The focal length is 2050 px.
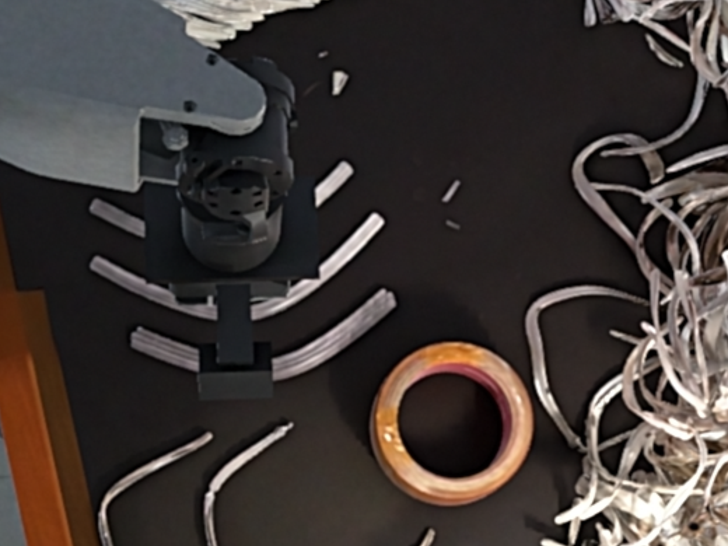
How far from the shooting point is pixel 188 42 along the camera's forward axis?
1.071 meters

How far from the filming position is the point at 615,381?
1.368 m

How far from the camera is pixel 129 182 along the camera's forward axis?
43.99 inches

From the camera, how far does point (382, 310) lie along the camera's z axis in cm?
136.8

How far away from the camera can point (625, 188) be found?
1.362 meters
